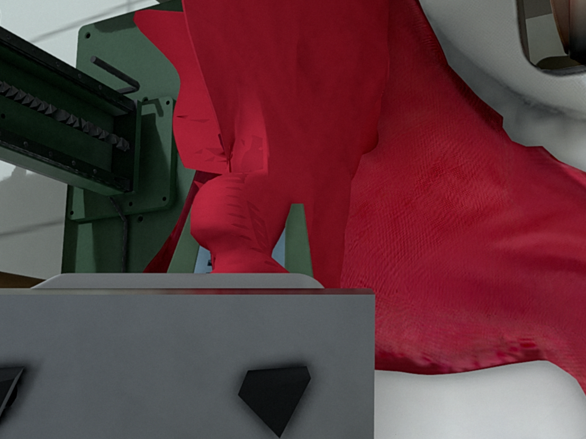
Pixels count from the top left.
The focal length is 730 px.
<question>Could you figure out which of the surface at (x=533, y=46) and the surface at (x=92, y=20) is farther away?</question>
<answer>surface at (x=92, y=20)</answer>
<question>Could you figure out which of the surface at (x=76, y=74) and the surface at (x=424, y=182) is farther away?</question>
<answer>surface at (x=76, y=74)</answer>
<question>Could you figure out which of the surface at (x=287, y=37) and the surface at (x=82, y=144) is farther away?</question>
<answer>surface at (x=82, y=144)</answer>
